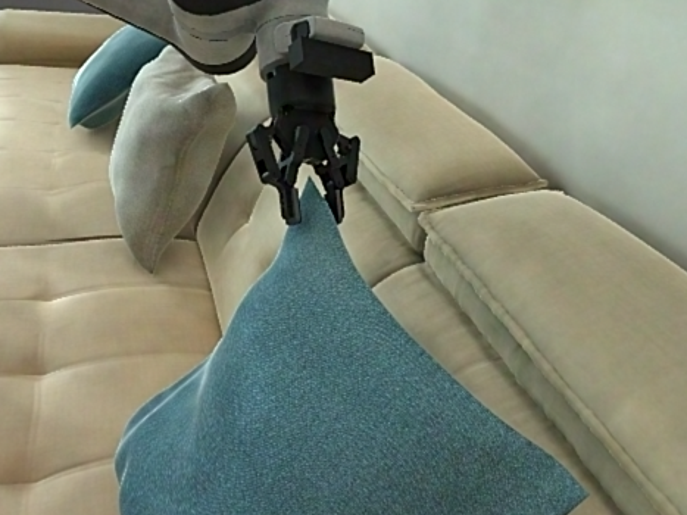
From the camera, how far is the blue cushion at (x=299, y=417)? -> 486 mm
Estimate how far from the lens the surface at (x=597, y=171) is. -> 752 mm
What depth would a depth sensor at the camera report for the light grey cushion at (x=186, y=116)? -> 1088 mm
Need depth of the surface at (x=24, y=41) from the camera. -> 2126 mm
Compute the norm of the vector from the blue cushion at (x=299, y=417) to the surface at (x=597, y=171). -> 499 mm
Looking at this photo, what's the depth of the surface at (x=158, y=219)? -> 1159 mm
